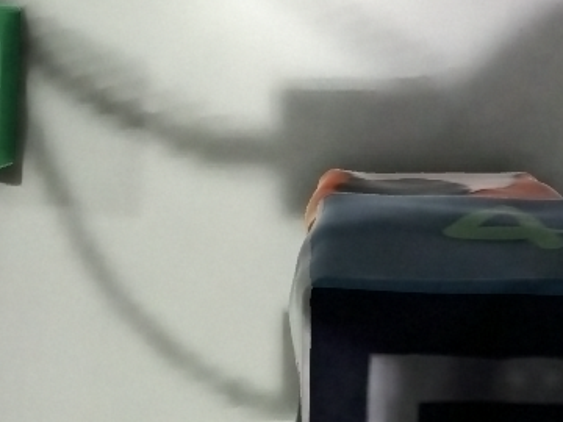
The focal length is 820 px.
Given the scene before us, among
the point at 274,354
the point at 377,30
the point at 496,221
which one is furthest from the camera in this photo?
the point at 274,354

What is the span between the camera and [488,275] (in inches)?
5.24

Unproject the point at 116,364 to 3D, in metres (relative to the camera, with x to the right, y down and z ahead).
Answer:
(-0.060, 0.057, 0.310)

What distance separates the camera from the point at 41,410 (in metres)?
0.316

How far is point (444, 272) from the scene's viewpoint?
135 mm

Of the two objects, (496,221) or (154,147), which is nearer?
(496,221)

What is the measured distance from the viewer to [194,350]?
0.307 m

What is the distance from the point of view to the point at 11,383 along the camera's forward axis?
1.034ft

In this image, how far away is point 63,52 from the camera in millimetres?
290

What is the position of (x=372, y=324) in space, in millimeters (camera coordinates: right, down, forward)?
(14, 17, 125)

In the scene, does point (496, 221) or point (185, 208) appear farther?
point (185, 208)

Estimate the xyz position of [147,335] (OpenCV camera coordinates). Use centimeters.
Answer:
(-4.8, 4.6, 30.7)

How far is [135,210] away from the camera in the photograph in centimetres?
29.9

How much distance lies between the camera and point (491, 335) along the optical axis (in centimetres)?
12.4

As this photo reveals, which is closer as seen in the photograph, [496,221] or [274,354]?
[496,221]

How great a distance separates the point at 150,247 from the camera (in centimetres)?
30.1

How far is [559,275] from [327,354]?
4.0cm

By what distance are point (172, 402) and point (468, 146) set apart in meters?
0.144

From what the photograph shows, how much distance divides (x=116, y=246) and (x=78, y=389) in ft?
0.188

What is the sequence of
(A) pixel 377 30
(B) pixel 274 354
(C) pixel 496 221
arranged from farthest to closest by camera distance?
1. (B) pixel 274 354
2. (A) pixel 377 30
3. (C) pixel 496 221

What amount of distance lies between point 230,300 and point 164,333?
0.090ft

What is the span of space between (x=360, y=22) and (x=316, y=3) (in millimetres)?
16
